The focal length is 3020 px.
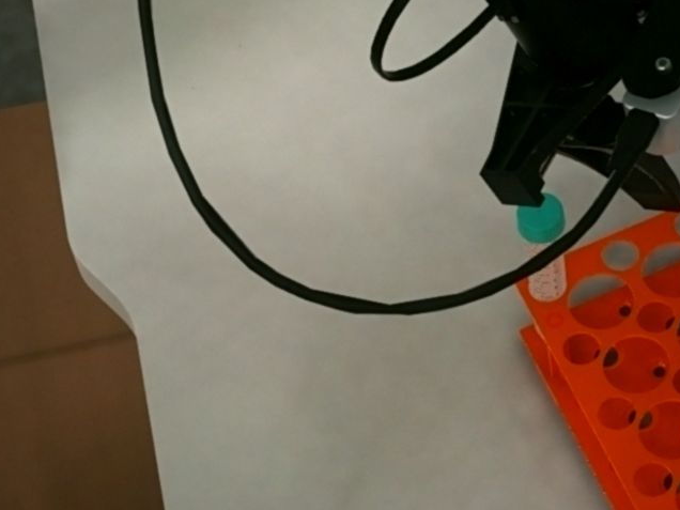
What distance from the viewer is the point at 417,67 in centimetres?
118.0

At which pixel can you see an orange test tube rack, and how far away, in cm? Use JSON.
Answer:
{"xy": [612, 458], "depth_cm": 131.1}

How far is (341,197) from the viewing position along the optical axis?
1.470 metres

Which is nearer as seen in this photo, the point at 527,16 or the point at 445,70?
the point at 527,16

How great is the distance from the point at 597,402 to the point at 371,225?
0.600 ft

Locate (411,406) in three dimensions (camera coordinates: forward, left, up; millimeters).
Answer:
(1403, -33, -71)

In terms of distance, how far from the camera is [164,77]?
1.522 meters

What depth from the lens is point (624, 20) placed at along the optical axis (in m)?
1.180

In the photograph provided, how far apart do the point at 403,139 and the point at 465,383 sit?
5.61 inches

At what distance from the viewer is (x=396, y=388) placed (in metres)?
1.409

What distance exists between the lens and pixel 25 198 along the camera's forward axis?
241.2 cm

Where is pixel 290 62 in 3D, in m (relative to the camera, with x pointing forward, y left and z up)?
(1.517, 0.025, 0.097)

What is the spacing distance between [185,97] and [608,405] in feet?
0.928

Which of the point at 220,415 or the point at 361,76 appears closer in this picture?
the point at 220,415

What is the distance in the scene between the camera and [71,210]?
4.876 ft

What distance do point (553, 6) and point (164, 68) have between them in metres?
0.398

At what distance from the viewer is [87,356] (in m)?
2.326
